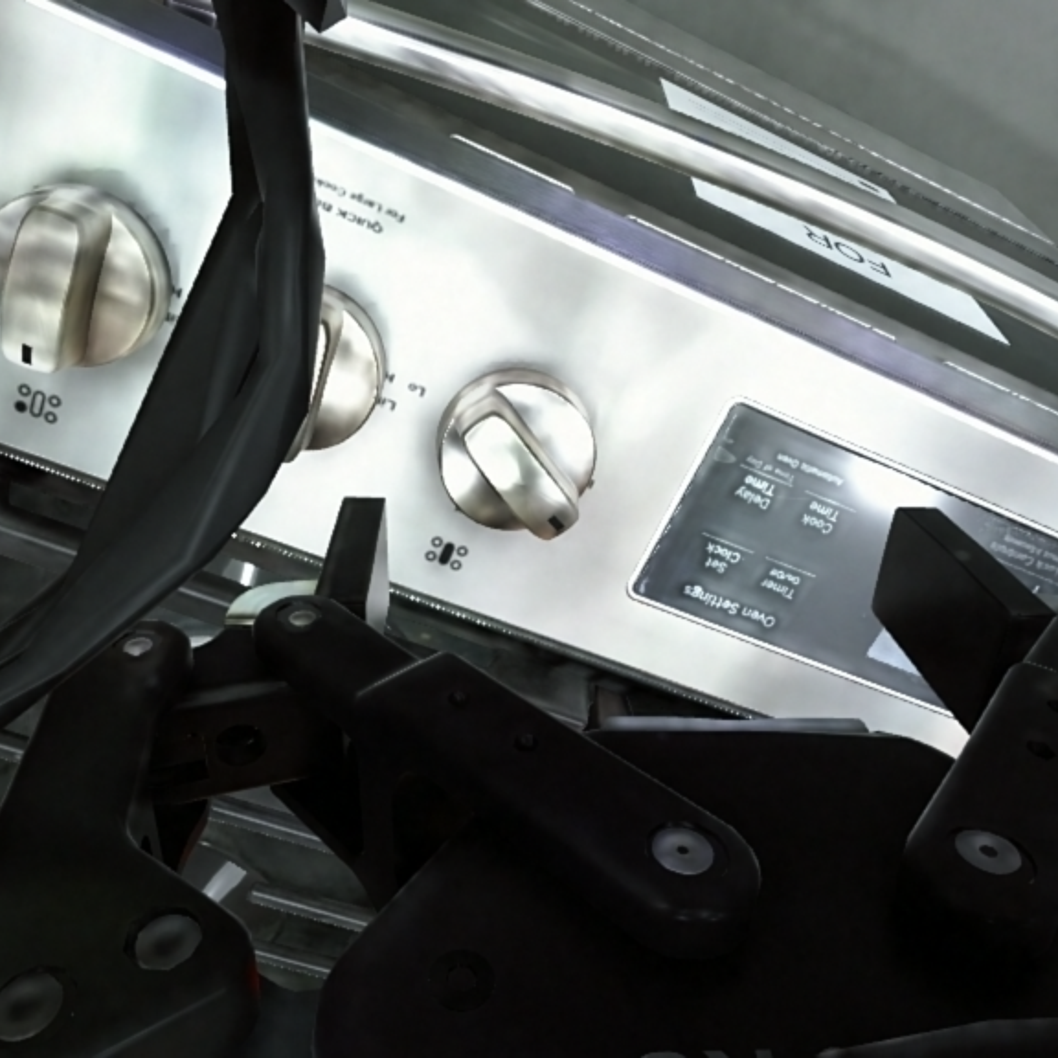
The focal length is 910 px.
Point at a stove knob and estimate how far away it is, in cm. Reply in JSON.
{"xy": [496, 436], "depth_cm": 26.1}
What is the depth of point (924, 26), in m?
1.017
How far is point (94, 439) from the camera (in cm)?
29.5
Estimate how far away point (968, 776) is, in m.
0.083
